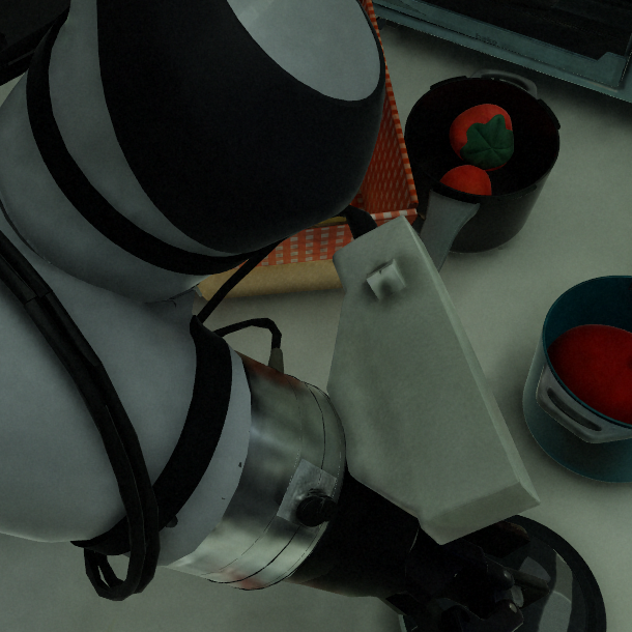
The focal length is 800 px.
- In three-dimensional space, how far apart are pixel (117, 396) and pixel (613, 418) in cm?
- 34.5 centimeters
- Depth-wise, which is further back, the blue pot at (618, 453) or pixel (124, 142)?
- The blue pot at (618, 453)
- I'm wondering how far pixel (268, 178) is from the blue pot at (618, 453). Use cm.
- 34.7 centimeters
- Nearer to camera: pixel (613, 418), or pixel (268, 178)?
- Pixel (268, 178)
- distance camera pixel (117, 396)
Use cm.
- 23.3 centimeters
